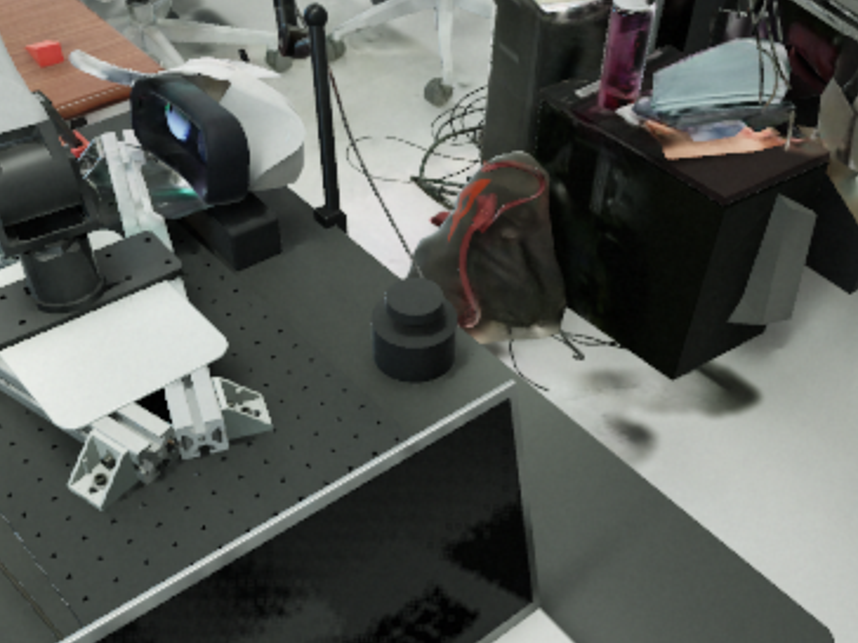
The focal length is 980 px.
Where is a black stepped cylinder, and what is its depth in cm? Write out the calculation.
Position in the image: (399, 342)
Opposite edges: (414, 277), (414, 383)
Apparent size = 383 - 277 = 106 px
Real size ~ 9.7 cm
Depth = focal length * real size / apparent size = 980 * 9.7 / 106 = 89.7 cm
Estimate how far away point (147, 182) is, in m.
1.005
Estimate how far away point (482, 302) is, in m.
1.938
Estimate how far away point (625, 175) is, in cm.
178.4
